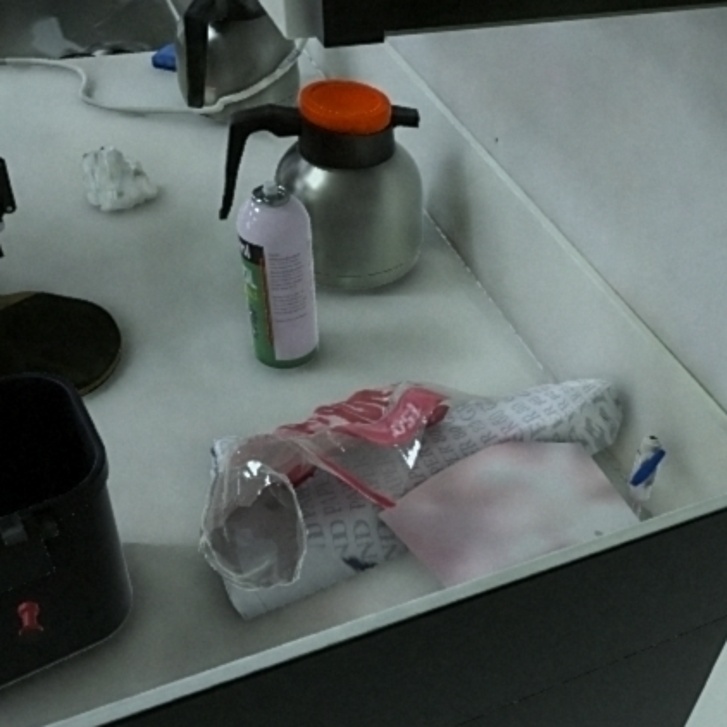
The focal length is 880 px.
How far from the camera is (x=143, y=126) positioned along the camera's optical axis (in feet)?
4.149

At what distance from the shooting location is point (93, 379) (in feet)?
2.824

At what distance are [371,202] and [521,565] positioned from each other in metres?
0.497

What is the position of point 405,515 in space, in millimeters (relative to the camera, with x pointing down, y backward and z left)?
(120, -685, -36)

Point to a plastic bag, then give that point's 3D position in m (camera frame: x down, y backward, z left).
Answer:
[362,434], at (0.055, -0.661, -0.003)

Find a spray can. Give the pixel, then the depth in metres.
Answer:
(260, 231), 0.785 metres

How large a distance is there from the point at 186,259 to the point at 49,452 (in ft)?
1.305

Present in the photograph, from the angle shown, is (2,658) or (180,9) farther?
(180,9)

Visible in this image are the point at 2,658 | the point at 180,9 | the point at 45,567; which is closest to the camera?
the point at 45,567

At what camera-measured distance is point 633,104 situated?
652 millimetres

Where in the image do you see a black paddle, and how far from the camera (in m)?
(28, 326), 0.917 m

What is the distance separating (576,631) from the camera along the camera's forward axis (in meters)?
0.572

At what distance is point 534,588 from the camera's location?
0.516m

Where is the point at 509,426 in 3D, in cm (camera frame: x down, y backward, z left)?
(5.6, -74.7, -12.8)

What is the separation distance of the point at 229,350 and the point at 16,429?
28.2 centimetres

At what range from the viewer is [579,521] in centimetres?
66.2

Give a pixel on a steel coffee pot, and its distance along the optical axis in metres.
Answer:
(204, 50), 1.170 metres

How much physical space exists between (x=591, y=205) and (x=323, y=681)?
1.482ft

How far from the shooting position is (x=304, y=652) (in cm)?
47.7

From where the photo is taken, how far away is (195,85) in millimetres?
1196

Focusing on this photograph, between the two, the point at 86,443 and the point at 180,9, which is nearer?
the point at 86,443
